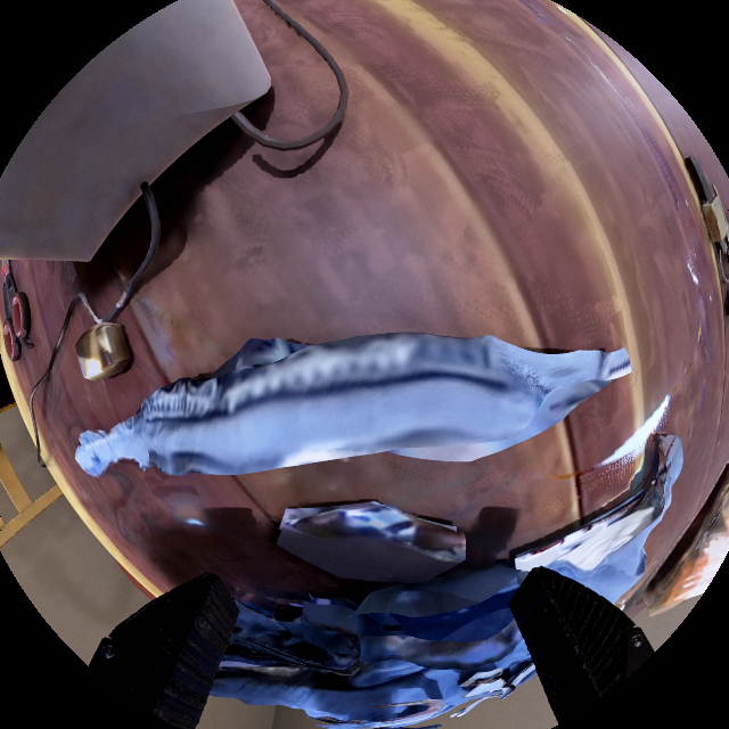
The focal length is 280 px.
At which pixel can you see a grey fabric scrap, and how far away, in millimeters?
(337,547), 111 millimeters

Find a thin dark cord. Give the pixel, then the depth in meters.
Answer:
(156, 240), 0.074 meters

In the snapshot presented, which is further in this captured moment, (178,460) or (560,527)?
(560,527)

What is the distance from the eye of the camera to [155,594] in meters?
0.15

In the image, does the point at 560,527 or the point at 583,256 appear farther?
the point at 560,527

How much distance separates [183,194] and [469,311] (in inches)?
4.96

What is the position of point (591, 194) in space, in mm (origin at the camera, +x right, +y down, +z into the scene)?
(106, -79, 84)

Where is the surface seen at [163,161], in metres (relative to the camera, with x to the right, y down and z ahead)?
(-0.067, -0.068, 0.060)

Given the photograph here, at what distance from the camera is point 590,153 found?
0.256 ft

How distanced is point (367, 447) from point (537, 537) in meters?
0.15

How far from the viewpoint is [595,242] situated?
8.9 cm

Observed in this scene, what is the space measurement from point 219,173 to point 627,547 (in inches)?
12.26

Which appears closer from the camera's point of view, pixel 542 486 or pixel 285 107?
pixel 285 107

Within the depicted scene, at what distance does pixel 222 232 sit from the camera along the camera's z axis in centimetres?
9.1

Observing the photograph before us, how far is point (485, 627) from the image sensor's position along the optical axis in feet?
0.30

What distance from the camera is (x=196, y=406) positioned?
0.07m

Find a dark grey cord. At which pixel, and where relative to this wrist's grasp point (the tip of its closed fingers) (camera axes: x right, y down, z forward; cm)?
[248,129], offset (-4.0, -15.1, -3.4)

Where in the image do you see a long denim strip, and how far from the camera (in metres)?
(481,377), 0.061 metres

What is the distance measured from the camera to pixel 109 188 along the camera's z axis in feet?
0.16

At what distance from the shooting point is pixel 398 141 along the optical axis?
3.26 inches

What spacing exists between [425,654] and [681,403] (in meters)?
0.23

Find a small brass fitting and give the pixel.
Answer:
(98,342)
